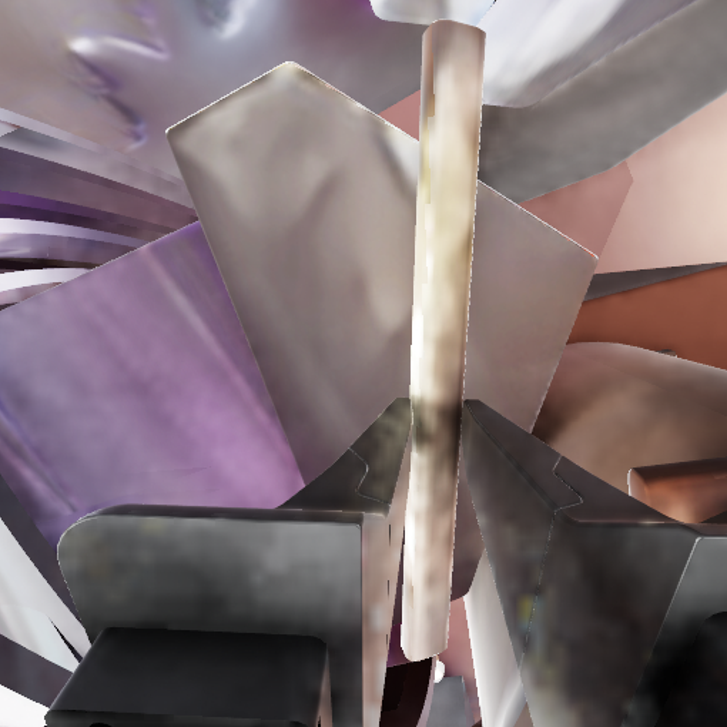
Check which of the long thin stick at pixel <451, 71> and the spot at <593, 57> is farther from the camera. spot at <593, 57>
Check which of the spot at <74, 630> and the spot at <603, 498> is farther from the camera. spot at <74, 630>
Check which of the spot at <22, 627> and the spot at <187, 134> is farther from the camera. spot at <22, 627>
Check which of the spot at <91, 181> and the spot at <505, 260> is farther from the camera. spot at <91, 181>
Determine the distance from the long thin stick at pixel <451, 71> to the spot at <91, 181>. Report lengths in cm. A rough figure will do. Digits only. 31
